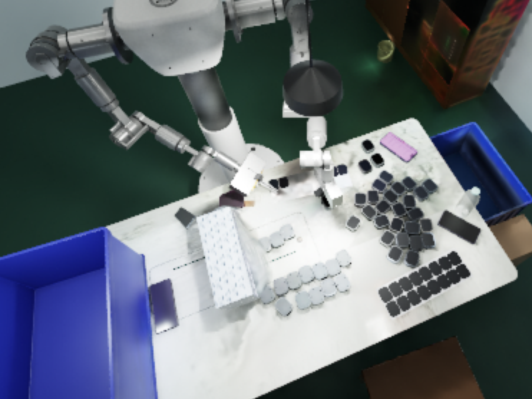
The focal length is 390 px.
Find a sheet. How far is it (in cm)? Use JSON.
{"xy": [415, 289], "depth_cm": 142.8}
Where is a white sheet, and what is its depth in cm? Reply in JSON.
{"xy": [301, 180], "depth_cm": 168.0}
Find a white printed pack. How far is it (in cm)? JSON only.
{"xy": [244, 253], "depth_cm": 147.5}
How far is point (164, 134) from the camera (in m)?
1.53
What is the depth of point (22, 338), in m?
1.33
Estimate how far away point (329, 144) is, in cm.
265.3
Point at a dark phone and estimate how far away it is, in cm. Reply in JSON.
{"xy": [161, 315], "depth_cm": 140.3}
